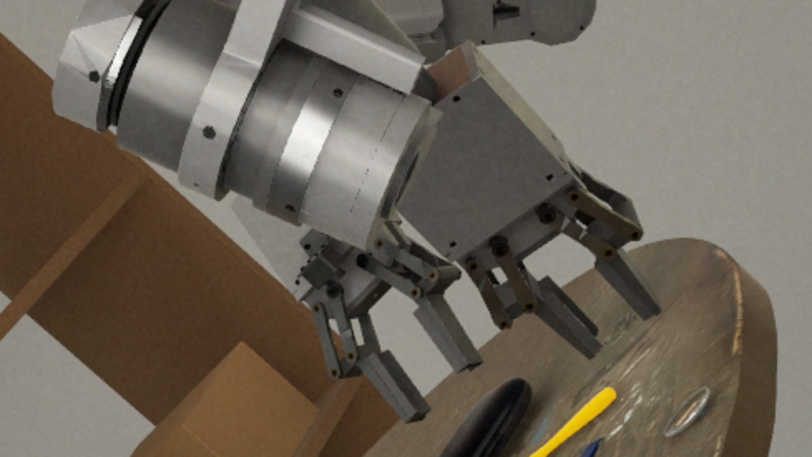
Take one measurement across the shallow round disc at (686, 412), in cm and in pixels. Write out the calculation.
Actual size ≈ 3.7 cm
Edges: (664, 435), (708, 390)
Size in the image = √((708 − 664)² + (435 − 390)²) = 63 px
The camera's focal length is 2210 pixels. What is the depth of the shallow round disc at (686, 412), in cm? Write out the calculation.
Depth = focal length × actual size / size in the image = 2210 × 3.7 / 63 = 129.8 cm
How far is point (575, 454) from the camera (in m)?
1.41
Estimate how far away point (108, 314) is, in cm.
326.0
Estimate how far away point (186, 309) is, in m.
3.22
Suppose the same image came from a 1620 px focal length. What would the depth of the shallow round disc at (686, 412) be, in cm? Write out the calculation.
Depth = focal length × actual size / size in the image = 1620 × 3.7 / 63 = 95.1 cm
